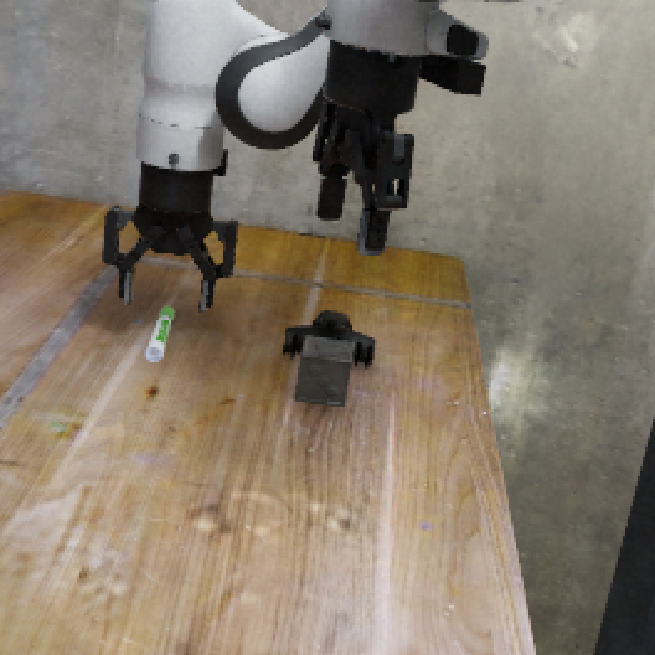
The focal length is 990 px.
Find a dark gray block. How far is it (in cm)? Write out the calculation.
Pixel: (333, 373)
Endpoints: (319, 404), (329, 337)
Size in pixels = sqrt((329 - 319)**2 + (404 - 337)**2) = 68 px
Real size ~ 7.5 cm
Distance from the camera = focal length * real size / size in pixels = 990 * 7.5 / 68 = 109.2 cm
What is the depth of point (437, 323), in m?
1.32
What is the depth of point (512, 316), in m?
1.66
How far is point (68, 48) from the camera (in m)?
1.50
